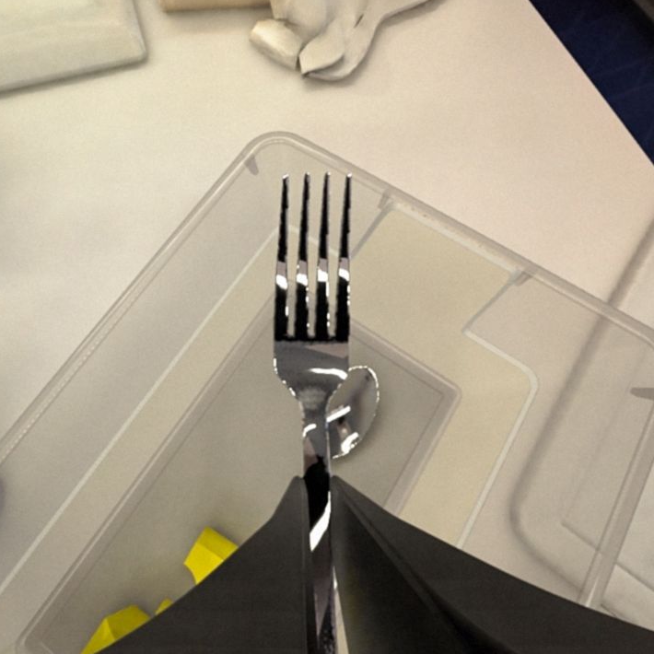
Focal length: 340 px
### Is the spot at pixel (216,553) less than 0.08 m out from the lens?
No.

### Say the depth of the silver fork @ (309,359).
That's 0.110 m.

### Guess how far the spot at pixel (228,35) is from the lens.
Maybe 0.322 m.

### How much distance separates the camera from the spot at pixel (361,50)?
I'd estimate 0.326 m.

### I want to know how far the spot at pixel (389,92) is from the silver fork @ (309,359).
I'd say 0.317 m.

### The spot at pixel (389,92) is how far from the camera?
The camera is 0.327 m from the spot at pixel (389,92).

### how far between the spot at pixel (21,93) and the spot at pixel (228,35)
About 0.197 m apart.

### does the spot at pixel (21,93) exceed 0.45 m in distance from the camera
No.

